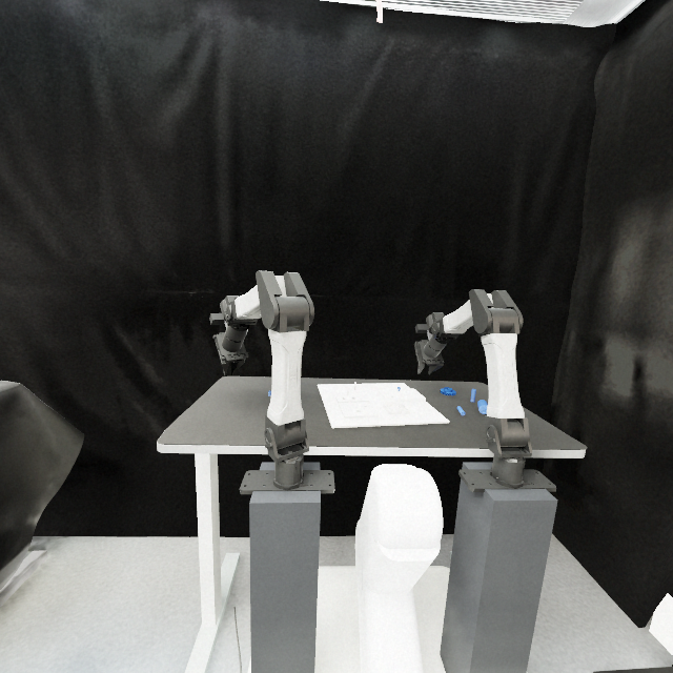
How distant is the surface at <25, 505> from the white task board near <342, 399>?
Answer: Approximately 142 cm.
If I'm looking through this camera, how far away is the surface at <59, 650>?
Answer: About 113 cm.
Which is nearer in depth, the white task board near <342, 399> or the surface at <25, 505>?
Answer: The white task board near <342, 399>, I think.
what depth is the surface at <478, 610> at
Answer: Depth: 69 cm.
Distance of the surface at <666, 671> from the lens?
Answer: Roughly 112 cm from the viewpoint.
